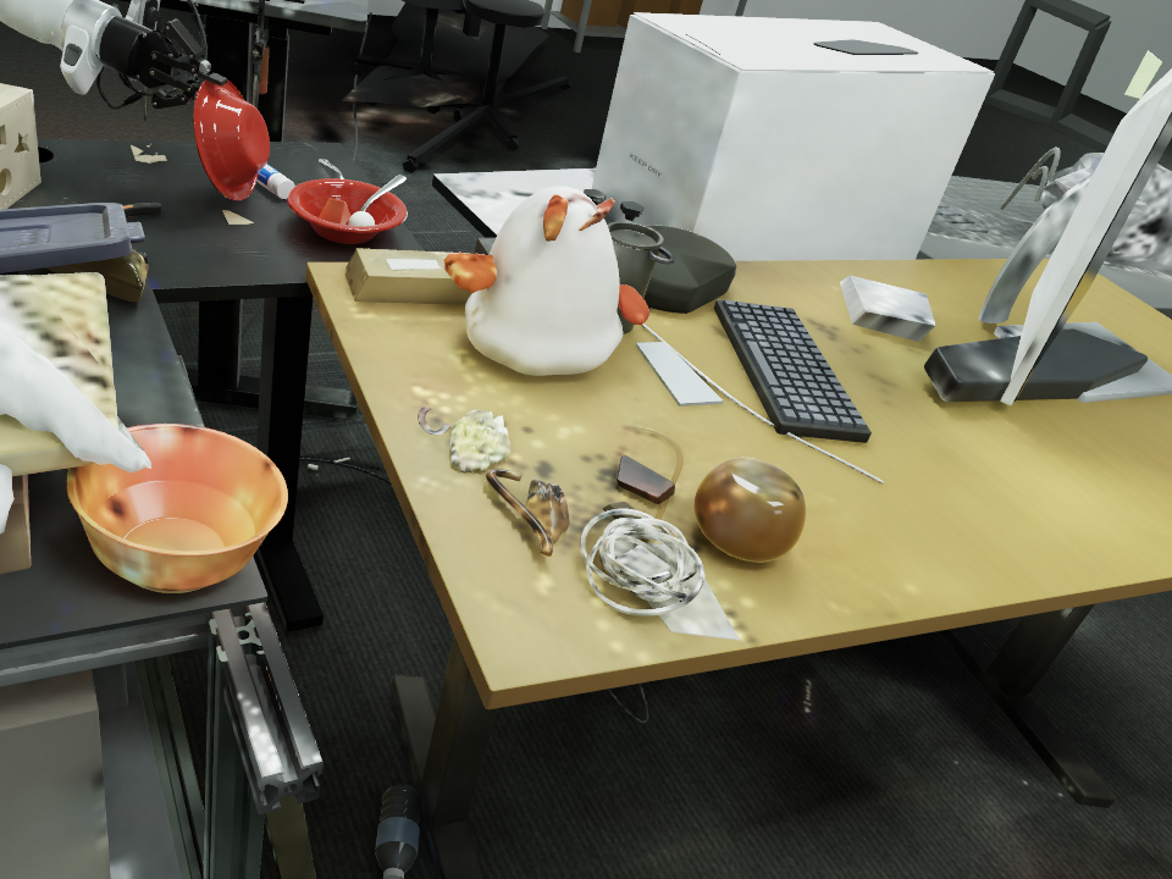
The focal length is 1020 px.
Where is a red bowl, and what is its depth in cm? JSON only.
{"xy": [225, 111], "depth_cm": 147.3}
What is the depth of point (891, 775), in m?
1.84
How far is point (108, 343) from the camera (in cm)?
87.1
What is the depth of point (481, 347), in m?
1.25
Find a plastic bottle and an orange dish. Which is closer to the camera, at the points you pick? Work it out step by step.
Plastic bottle: at (405, 845), depth ≈ 149.2 cm
Orange dish: at (215, 513), depth ≈ 87.9 cm
Comparison: 87.9 < 149.2
Answer: orange dish
